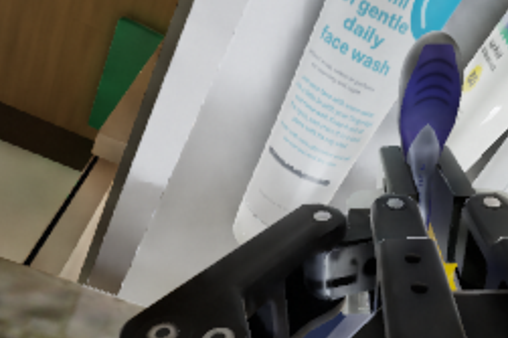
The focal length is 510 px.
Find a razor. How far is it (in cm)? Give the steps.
Position in the image: (419, 128)
Opposite edges: (396, 123), (448, 133)
Apparent size = √((448 - 396)² + (133 - 123)²) = 53 px
Real size ≈ 1.5 cm
Depth = focal length × real size / apparent size = 510 × 1.5 / 53 = 14.4 cm
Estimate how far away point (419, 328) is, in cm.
7.9
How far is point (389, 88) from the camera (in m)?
0.211
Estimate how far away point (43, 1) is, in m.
0.908
